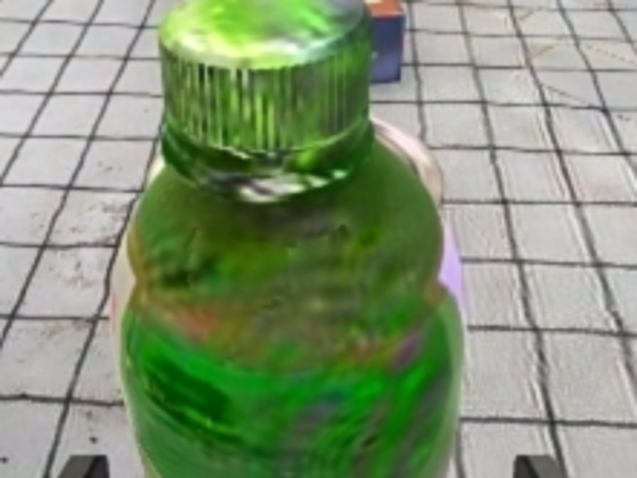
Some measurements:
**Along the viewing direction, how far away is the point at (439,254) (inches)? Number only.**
5.3

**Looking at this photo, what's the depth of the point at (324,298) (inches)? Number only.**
4.8

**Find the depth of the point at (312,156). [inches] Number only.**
4.5

